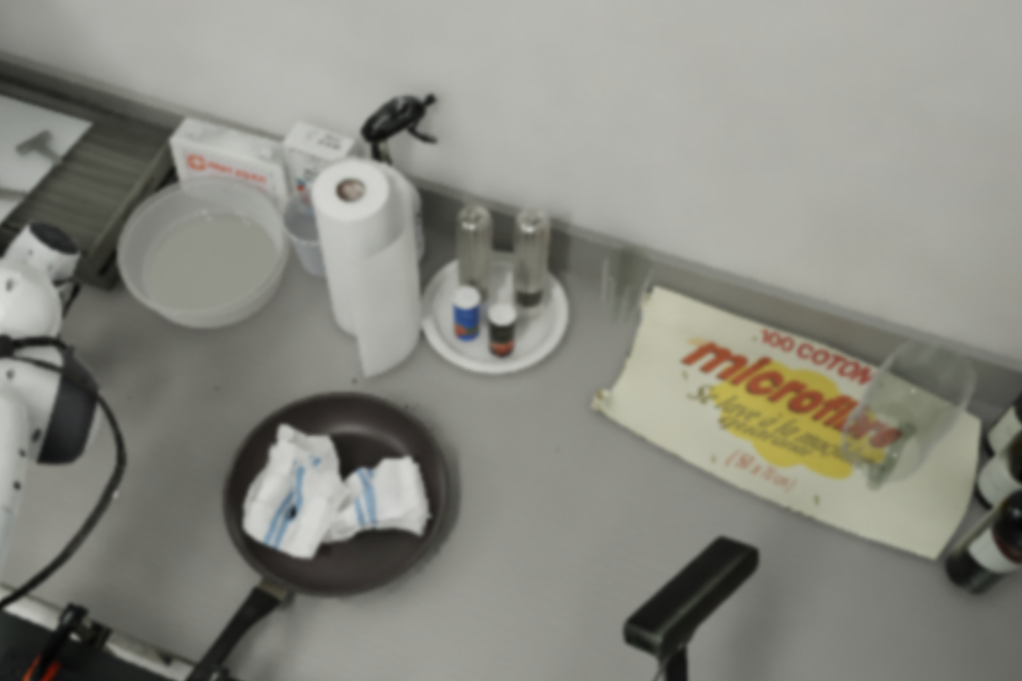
How far from the yellow packaging at (759, 416) is the dark wine bottle at (981, 569) in m?
Answer:
It comes to 0.37 m.
The length of the white paper towel roll is what in m?
Answer:
0.32 m or so.
Tell me the distance between the camera and the dark wine bottle at (981, 569). I need it in m.
Answer:
That's 1.40 m.
Distance of the yellow packaging from the lens in m?
Answer:
It's about 1.59 m away.
